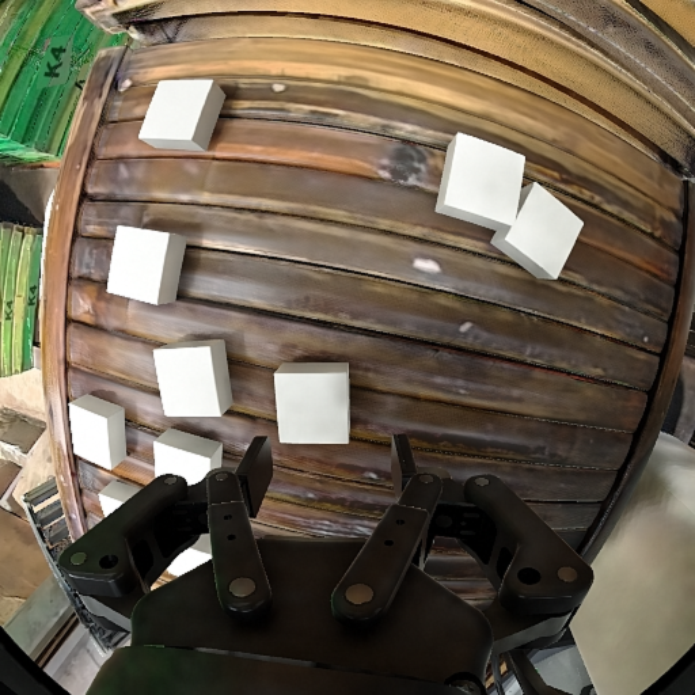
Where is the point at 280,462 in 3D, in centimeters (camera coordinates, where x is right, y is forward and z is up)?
(-5.1, 25.0, -8.7)

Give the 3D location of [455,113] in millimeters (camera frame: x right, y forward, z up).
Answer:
(75, 196, 162)

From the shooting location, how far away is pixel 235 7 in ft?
0.53

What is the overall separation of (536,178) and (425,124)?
0.09m

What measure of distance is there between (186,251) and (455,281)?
0.19 metres

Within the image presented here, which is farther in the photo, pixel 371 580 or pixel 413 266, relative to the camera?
pixel 413 266

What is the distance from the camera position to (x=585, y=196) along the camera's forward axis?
20.3 cm

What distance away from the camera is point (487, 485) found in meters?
0.10

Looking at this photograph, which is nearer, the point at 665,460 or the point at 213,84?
the point at 213,84

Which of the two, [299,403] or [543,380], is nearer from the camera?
[299,403]

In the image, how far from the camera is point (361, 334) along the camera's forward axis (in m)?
0.23

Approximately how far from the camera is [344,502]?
254 millimetres

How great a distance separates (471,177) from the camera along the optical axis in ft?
0.59

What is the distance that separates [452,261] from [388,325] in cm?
6.0

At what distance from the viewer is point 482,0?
5.17 inches

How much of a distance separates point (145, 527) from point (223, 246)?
7.24 inches

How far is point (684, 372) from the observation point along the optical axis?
38.5cm
